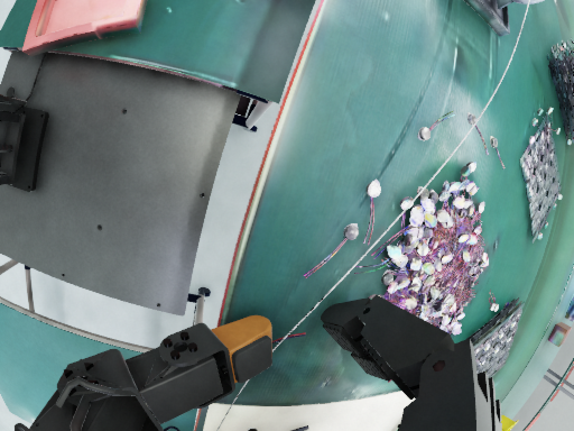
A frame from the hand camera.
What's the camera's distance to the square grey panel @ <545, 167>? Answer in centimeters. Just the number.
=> 18.2
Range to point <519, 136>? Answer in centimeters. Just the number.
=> 16.4
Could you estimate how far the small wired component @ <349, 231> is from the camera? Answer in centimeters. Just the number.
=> 13.2
